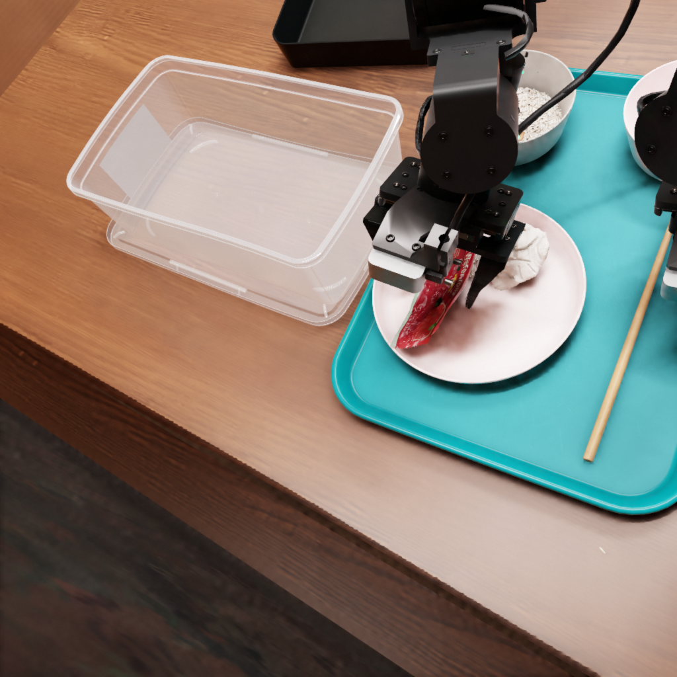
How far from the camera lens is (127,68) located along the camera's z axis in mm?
897

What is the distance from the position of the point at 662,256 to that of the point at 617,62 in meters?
0.240

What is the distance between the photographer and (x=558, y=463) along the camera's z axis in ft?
1.700

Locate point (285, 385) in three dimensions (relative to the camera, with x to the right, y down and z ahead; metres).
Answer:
(-0.050, 0.045, 0.621)

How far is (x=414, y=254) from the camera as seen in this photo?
1.503ft

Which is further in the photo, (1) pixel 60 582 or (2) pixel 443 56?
(2) pixel 443 56

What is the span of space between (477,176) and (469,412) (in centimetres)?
22.3

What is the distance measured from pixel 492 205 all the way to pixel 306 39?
43.9 centimetres

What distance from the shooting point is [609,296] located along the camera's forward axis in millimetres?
565

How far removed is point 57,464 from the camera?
564mm

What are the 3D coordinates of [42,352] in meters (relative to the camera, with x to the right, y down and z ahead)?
(-0.325, 0.015, 0.723)

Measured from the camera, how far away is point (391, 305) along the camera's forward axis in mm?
617

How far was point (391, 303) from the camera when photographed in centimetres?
61.7

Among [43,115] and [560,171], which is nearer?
[560,171]

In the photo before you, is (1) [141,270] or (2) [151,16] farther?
(2) [151,16]

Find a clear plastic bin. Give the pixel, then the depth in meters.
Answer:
(252, 138), 0.754 meters

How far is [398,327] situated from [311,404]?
0.107 meters

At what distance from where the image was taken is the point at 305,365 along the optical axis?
625mm
